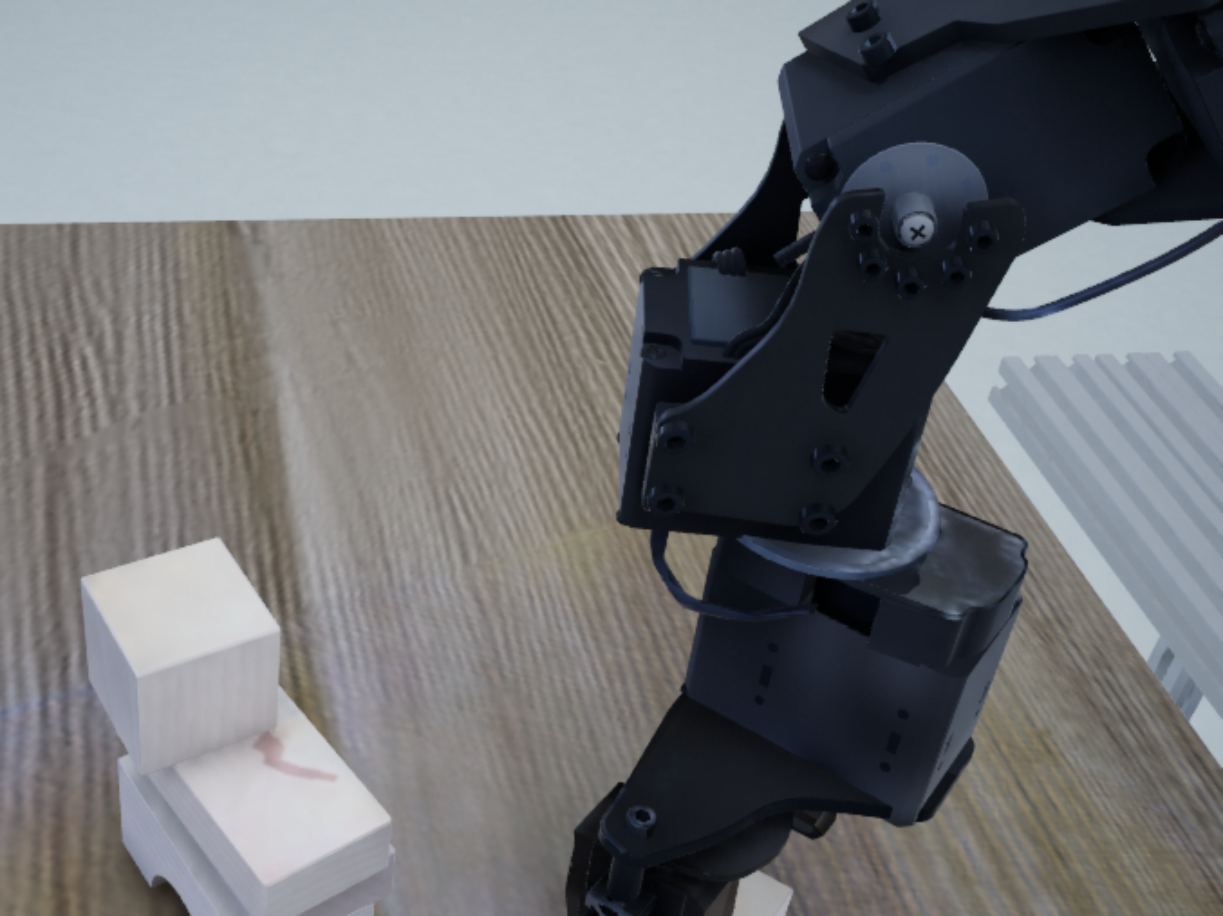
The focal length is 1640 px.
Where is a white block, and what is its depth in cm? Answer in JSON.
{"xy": [197, 671], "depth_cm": 30.5}
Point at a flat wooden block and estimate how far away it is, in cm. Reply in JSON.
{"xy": [335, 833], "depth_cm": 31.2}
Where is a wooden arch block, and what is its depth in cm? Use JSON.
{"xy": [149, 826], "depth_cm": 35.5}
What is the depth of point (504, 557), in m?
0.47
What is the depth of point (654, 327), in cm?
24.8
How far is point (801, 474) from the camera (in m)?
0.24
